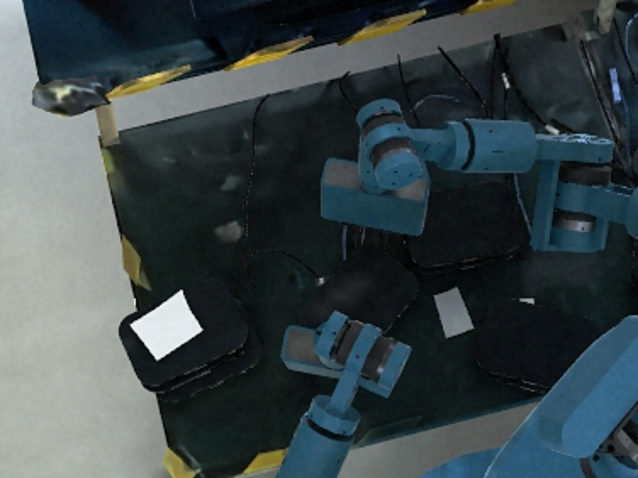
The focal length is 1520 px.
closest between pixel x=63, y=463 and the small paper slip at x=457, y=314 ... The small paper slip at x=457, y=314.
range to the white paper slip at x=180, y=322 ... 2.09 metres.
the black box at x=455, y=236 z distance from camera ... 2.16 metres.
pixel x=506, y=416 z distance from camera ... 2.91 metres.
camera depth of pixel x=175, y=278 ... 2.21 metres.
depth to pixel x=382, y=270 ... 2.14 metres.
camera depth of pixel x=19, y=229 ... 3.08 metres.
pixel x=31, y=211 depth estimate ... 3.10 metres.
